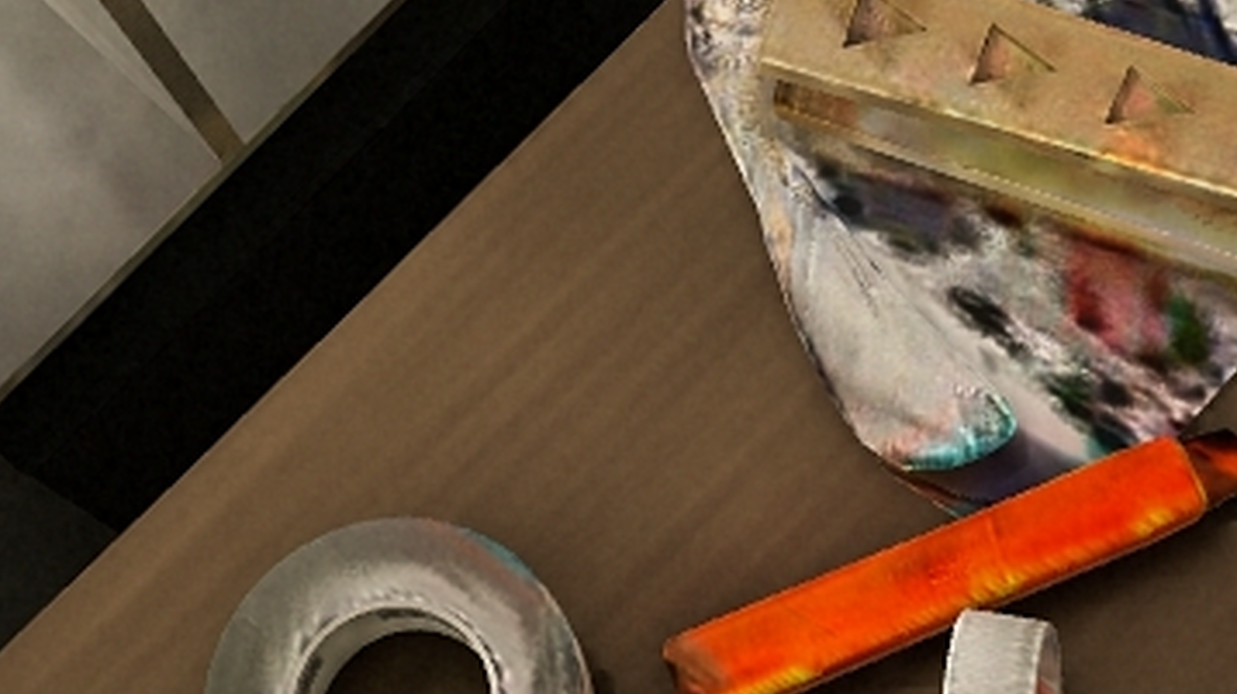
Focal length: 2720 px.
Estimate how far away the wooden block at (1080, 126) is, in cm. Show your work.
Actual size ≈ 6.5 cm
Edge pixels: (1054, 210), (1113, 27)
Size in the image = √((1113 - 1054)² + (210 - 27)²) = 192 px
Distance = focal length × actual size / size in the image = 2720 × 6.5 / 192 = 92.1 cm
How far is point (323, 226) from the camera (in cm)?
121.5
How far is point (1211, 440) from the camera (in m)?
0.85
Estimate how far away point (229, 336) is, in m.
1.22
